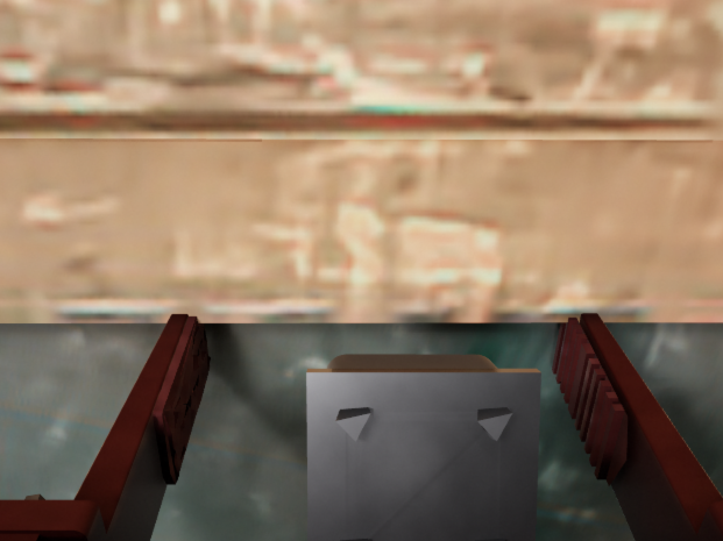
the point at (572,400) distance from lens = 0.168 m
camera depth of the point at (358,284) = 0.167 m
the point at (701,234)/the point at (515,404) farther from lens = the point at (701,234)
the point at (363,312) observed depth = 0.171 m
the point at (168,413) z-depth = 0.141 m
